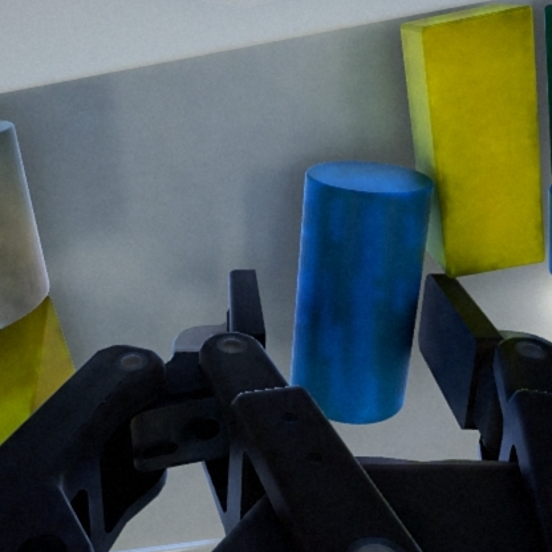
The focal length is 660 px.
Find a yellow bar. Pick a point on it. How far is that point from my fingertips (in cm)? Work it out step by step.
Where the fingertips would meet: at (338, 302), depth: about 17.2 cm
Yellow bar: at (443, 60), depth: about 14.3 cm
Forward = object depth - fingertip depth = 14.3 - 17.2 = -2.9 cm
Right of the fingertips: about 1.8 cm
Down from the fingertips: about -5.6 cm
Total distance = sqrt(forward^2 + right^2 + down^2) = sqrt((-2.9)^2 + 1.8^2 + (-5.6)^2) = 6.6 cm
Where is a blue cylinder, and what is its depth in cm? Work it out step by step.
Location: (352, 345)
Edge pixels: (347, 423), (371, 162)
Apparent size = sqrt((371 - 347)^2 + (423 - 162)^2) = 262 px
Real size: about 6.4 cm
Depth = focal length * real size / apparent size = 660 * 6.4 / 262 = 16.1 cm
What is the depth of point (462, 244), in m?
0.16
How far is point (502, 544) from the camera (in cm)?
8.2
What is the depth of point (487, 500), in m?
0.09
